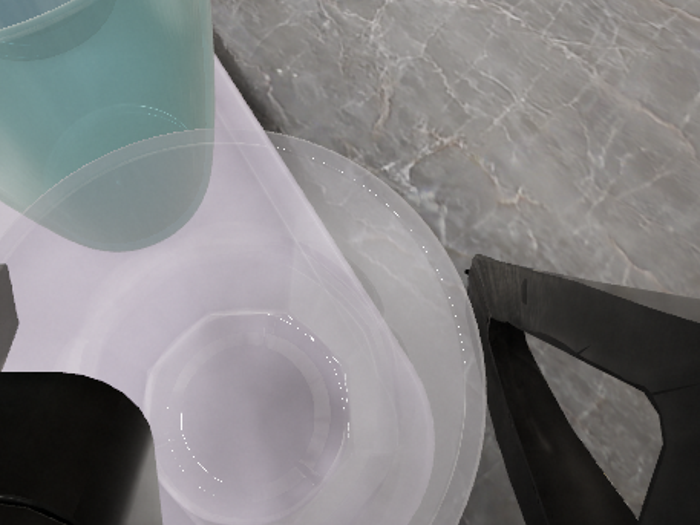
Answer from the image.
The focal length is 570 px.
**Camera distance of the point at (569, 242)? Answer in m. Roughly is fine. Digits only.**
0.21

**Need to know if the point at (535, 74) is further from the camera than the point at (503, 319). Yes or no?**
Yes.

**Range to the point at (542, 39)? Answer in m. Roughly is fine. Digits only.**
0.24

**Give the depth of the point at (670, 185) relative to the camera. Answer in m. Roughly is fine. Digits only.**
0.22

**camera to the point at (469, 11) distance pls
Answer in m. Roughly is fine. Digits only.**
0.24

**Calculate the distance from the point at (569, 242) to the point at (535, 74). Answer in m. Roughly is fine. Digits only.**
0.07

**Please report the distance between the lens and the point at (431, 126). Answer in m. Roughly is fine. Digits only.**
0.22

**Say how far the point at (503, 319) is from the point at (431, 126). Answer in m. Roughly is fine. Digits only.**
0.13

